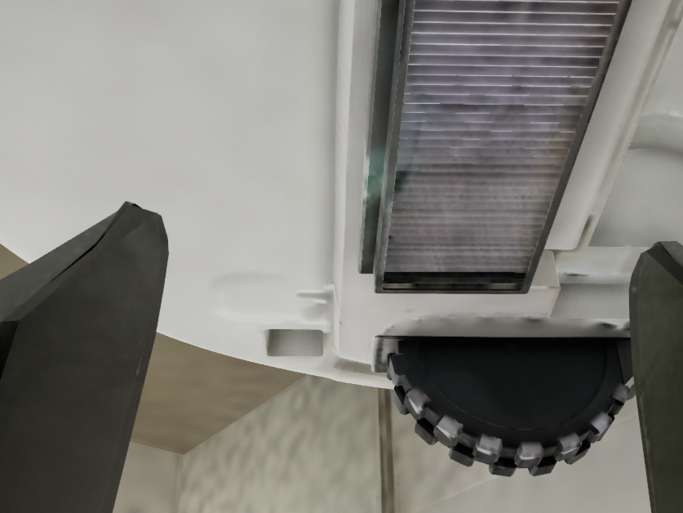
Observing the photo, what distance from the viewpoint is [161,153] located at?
242 millimetres

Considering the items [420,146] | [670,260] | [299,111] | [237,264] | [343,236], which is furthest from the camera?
[237,264]

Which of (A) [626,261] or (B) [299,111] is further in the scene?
(A) [626,261]

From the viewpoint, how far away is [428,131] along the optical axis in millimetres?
204

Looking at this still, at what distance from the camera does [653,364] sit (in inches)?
5.29

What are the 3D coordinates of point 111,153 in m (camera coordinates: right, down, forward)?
(-0.056, -0.025, 0.243)

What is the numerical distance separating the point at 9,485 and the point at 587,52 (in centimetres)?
13.3

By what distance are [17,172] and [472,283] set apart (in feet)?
0.387

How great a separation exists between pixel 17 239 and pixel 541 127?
149 mm

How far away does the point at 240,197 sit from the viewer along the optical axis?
25.7 centimetres

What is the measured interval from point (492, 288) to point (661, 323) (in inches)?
4.84

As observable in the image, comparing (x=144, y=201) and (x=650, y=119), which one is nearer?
(x=144, y=201)

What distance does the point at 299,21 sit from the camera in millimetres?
207

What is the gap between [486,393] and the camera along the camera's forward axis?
0.291 meters

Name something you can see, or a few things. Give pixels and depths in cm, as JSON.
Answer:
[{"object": "pleated filter", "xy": [449, 160], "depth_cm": 21.1}]

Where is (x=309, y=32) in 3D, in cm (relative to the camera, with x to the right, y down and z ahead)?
(-0.7, -4.8, 21.0)

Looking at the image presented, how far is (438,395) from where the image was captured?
289mm

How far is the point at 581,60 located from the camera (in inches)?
7.37
